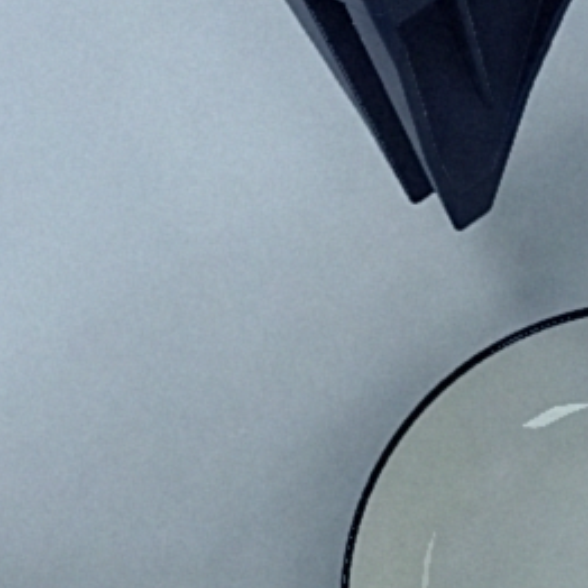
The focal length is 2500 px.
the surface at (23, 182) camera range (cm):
79.8
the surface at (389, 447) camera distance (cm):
71.8
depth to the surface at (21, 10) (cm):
82.2
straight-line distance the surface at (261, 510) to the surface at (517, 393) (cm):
8.5
